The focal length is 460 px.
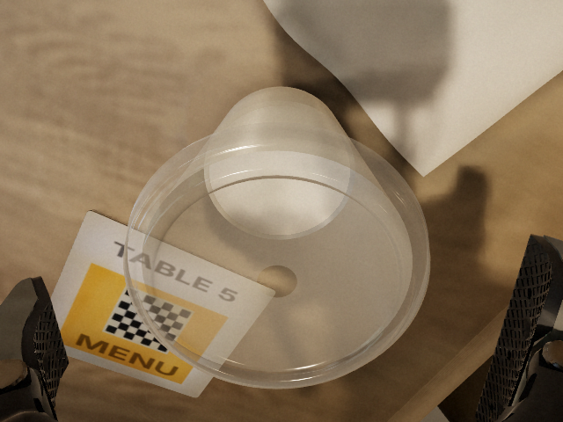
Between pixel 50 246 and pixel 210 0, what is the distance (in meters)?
0.16

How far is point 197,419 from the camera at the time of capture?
13.02 inches

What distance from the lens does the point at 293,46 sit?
20.8cm

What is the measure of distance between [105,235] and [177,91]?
0.302 feet

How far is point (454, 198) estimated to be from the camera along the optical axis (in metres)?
0.24

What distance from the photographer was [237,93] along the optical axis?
0.22 m

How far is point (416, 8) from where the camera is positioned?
0.645 ft

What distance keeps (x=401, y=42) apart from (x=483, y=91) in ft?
0.15

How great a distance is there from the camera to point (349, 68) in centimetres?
20.9

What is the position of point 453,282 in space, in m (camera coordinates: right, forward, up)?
(0.102, 0.272, -0.042)

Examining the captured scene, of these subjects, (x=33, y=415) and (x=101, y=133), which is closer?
(x=33, y=415)

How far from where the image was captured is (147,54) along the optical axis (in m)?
0.21

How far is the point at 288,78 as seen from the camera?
0.704ft

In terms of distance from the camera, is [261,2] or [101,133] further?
[101,133]

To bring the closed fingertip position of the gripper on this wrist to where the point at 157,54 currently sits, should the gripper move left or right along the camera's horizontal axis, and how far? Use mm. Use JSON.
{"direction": "left", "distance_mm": 56}

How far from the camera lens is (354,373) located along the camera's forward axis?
30.8 centimetres

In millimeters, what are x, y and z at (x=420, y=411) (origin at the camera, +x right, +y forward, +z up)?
(99, 329, -143)

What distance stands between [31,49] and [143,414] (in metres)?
0.25

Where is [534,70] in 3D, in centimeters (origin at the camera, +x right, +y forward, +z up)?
(11.4, 20.8, 6.3)

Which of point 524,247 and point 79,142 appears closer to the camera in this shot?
point 79,142

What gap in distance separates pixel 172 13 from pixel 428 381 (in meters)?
0.27

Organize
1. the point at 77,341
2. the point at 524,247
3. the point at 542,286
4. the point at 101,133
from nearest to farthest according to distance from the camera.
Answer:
the point at 542,286 → the point at 101,133 → the point at 524,247 → the point at 77,341

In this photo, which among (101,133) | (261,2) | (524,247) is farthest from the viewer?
(524,247)

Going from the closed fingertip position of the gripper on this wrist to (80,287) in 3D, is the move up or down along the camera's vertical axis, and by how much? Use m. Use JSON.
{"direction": "down", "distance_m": 0.029}

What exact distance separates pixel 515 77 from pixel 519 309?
14.5 centimetres

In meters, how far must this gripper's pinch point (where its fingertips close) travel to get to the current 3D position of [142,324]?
0.18

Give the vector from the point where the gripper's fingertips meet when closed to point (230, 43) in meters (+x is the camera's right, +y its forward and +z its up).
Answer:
(-0.023, 0.068, 0.092)
